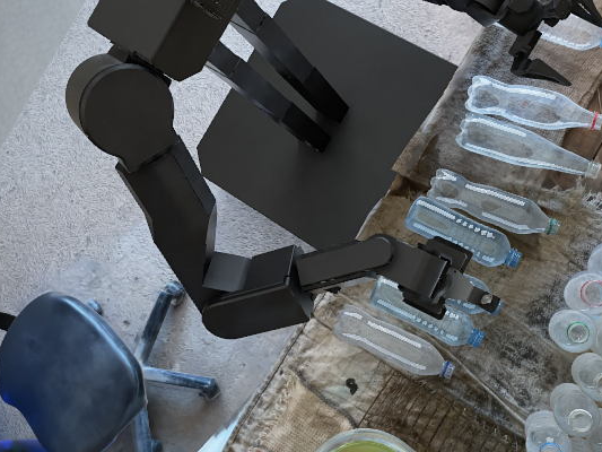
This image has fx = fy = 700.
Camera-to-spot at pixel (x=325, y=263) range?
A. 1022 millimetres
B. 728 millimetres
A
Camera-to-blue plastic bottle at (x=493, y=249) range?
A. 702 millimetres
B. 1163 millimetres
B
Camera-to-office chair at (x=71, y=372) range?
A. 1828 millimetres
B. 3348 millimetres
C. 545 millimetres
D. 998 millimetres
A
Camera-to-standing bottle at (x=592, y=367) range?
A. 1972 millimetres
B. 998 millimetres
B
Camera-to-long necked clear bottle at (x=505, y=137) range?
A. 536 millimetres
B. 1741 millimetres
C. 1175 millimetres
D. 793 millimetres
C
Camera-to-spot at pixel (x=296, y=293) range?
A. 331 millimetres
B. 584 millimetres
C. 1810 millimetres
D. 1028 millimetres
D
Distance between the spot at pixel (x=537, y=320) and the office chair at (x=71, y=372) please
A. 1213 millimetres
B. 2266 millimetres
A
